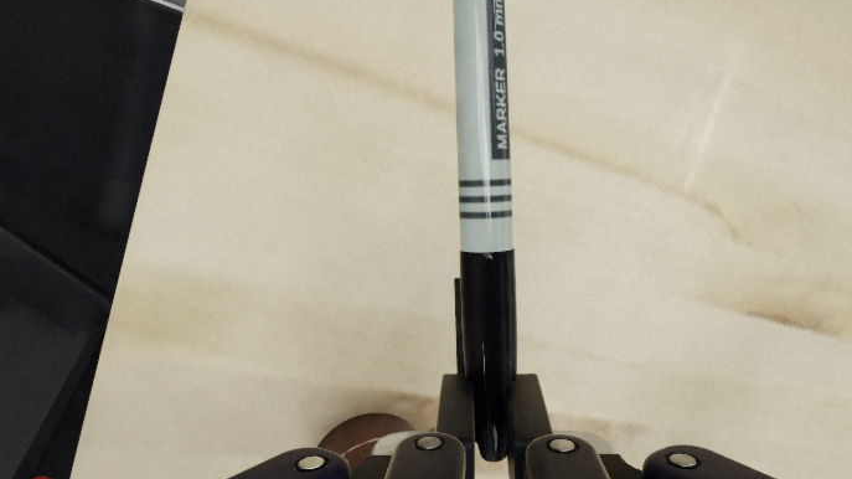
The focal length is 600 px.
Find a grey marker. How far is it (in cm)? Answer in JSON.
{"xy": [478, 13], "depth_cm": 12.6}
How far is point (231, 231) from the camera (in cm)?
25.7
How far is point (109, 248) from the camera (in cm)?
102.5
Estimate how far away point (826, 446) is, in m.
0.449
